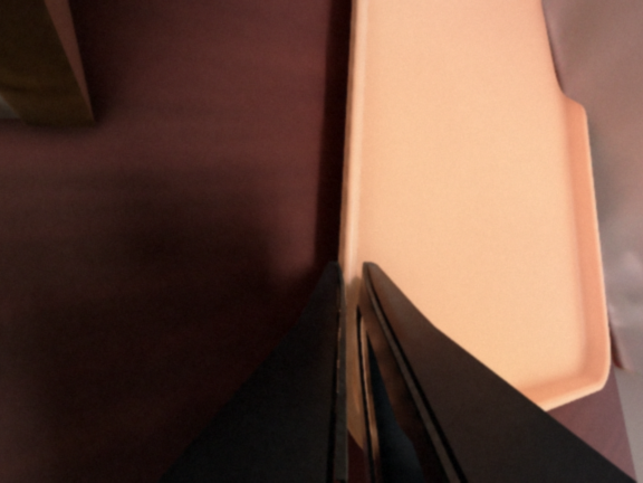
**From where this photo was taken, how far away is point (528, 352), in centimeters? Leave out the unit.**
14.9

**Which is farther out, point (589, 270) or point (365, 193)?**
point (589, 270)

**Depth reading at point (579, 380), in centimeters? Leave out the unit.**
16.2

